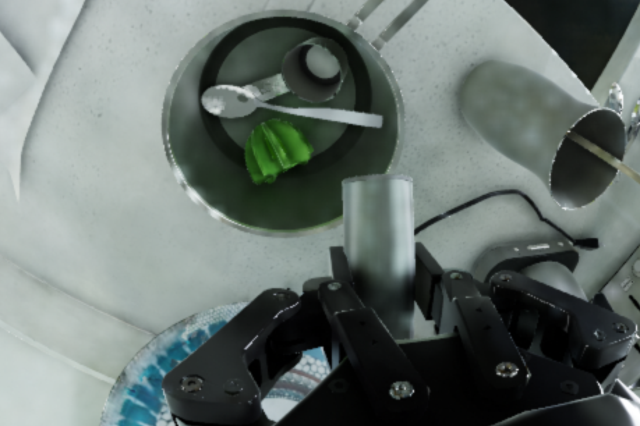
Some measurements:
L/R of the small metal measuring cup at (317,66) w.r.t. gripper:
left
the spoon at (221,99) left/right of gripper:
left
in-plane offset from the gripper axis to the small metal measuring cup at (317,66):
left 2.3 cm; up 10.8 cm
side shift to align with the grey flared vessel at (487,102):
right 12.4 cm
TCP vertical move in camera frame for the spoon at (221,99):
up
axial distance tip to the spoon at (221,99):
17.1 cm
